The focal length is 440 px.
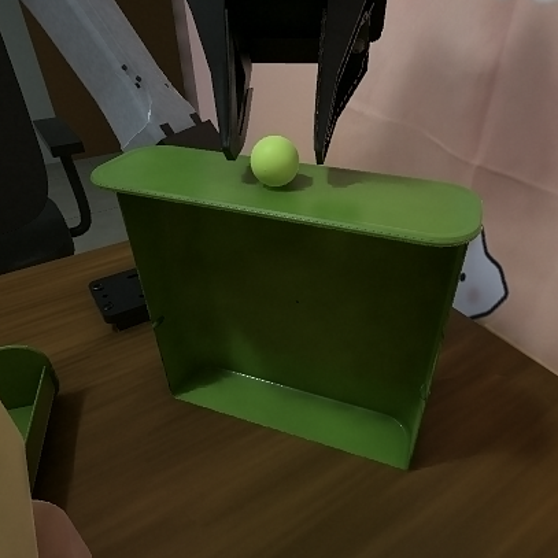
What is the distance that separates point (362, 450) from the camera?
315 millimetres

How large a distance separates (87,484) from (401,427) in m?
0.226

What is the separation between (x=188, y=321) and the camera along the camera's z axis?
13.95 inches

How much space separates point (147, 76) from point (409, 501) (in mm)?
384

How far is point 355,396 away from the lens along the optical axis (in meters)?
0.336

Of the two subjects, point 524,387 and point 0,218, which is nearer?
point 524,387

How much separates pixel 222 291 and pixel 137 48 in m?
0.221

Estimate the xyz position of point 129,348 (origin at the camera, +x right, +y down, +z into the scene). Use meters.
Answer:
(-0.138, 0.065, 0.415)

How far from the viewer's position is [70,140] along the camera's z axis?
3.546 feet

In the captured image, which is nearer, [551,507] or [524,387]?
[551,507]

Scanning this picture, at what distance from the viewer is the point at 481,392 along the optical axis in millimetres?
355

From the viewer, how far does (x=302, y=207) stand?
20.4cm

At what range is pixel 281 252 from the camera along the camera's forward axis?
28.9cm

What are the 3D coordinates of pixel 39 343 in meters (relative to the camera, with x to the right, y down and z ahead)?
(-0.224, 0.061, 0.426)

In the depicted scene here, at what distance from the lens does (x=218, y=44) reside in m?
0.208

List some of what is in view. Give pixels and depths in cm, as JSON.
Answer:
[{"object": "green drawer", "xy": [329, 353], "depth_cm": 32.2}]

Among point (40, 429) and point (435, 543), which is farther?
point (40, 429)

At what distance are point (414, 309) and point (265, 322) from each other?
113 mm
